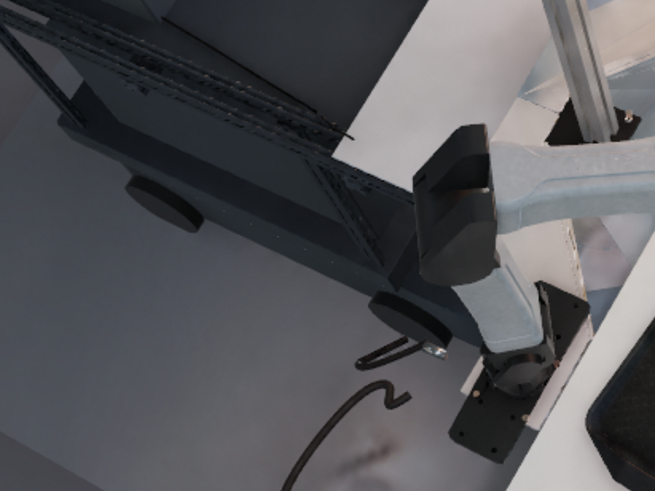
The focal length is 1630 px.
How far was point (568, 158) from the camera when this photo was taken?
131.8 cm

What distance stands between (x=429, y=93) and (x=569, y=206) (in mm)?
607

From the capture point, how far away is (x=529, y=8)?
192.0 centimetres

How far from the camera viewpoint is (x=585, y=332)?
1727 mm

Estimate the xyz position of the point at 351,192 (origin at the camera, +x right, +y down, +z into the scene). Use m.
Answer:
(0.034, -0.074, 2.270)

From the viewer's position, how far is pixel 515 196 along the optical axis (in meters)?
1.306

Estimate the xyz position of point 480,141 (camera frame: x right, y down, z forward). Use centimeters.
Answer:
(12.5, -8.5, 132.6)

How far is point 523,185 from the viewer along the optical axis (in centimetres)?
131.0

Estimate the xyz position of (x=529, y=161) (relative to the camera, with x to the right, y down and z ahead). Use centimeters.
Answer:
(16.4, -6.8, 131.9)

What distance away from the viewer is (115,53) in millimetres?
2332

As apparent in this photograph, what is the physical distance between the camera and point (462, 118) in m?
1.885

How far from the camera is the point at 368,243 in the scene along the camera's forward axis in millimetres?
2320

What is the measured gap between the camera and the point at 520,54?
1898mm
